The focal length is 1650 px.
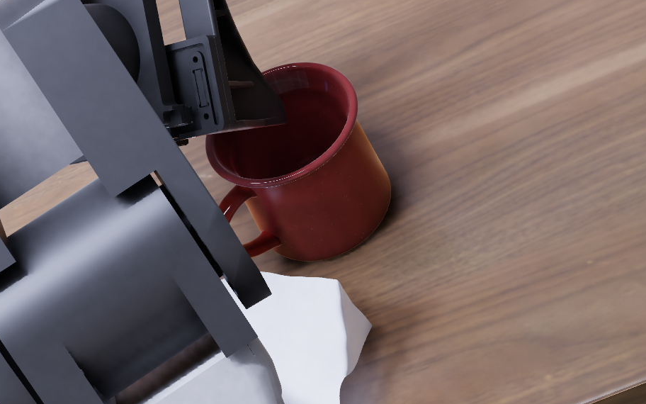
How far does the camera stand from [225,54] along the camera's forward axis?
0.891m

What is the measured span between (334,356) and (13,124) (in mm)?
364

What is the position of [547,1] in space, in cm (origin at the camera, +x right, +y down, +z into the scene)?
(14.2, -12.6, 104.2)

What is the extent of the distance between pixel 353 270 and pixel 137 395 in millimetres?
424

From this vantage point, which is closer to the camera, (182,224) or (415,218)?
(182,224)

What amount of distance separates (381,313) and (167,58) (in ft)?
0.618

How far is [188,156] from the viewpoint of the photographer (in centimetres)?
106.5

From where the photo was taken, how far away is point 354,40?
108.1 cm

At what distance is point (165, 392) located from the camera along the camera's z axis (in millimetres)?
520

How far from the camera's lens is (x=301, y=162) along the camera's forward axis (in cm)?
101.6

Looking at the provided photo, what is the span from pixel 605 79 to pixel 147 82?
0.288 m

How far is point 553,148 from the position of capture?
0.962 meters

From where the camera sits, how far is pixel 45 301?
50.4cm

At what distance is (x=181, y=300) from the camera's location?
51.2 cm

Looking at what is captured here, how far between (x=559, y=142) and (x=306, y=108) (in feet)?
0.492

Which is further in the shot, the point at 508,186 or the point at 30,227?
the point at 508,186

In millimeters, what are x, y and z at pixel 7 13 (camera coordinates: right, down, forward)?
(-98, -59, 515)

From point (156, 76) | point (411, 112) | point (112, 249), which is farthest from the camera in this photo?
point (411, 112)

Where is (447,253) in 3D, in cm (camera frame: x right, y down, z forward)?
(7.1, 2.9, 94.0)

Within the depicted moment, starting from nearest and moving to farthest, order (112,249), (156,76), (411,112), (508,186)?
(112,249)
(156,76)
(508,186)
(411,112)

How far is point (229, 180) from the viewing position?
923 millimetres

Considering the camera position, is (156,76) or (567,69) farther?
(567,69)
